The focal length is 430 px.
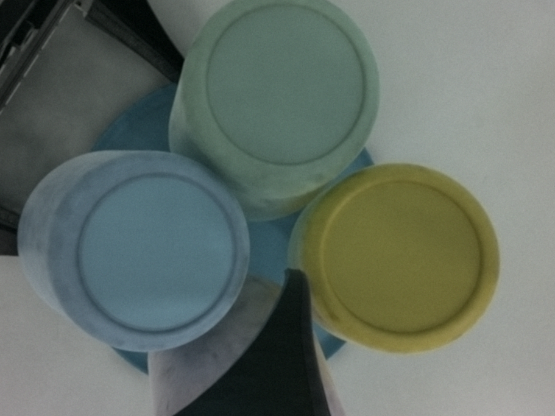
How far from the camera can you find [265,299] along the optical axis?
0.171 m

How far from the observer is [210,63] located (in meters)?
0.115

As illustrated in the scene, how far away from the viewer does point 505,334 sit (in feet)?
0.958

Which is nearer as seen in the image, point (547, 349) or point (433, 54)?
point (433, 54)

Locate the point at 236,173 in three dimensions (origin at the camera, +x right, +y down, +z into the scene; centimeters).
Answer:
(-1.2, -1.0, 11.8)

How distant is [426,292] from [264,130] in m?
0.065

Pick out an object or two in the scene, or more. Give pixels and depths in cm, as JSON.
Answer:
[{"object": "green cup", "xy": [256, 81], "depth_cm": 11.6}, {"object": "light blue cup", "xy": [169, 257], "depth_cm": 11.3}, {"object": "yellow cup", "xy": [365, 253], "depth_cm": 12.8}]

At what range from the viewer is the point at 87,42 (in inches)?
9.23

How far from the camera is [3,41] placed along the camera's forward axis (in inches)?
6.61

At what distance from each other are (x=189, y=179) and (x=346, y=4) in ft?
0.654

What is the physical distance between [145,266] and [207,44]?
6.1cm

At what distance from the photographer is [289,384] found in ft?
0.198

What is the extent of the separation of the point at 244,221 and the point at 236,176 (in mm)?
14

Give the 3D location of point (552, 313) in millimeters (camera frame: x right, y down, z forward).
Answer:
(185, 72, 299)

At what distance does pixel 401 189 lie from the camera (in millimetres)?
129

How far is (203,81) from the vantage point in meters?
0.113

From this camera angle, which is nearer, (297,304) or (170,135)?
(297,304)

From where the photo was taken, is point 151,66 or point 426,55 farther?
point 426,55
